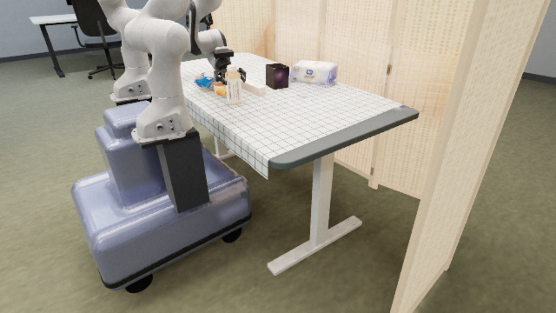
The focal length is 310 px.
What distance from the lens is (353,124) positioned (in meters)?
1.230

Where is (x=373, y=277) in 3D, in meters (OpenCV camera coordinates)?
(0.450, 0.568, 1.468)

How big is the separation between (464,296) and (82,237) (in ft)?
6.338

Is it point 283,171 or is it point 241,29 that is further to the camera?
point 241,29

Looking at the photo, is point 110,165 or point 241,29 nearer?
point 110,165

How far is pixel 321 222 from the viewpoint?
5.029 ft

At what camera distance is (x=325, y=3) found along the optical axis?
1.876 m

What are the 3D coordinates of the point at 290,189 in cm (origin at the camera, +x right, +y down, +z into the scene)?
(8.3, 22.1, 207.0)

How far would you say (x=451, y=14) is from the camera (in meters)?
1.421

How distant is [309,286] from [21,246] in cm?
153.7

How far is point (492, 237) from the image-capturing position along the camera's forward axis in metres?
1.675

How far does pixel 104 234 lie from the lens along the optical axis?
1202 mm

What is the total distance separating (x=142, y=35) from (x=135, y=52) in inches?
19.28

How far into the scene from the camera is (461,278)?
145.7 cm

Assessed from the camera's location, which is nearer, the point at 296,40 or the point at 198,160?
the point at 198,160

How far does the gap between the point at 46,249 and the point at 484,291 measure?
215.9cm

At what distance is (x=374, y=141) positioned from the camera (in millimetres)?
1928
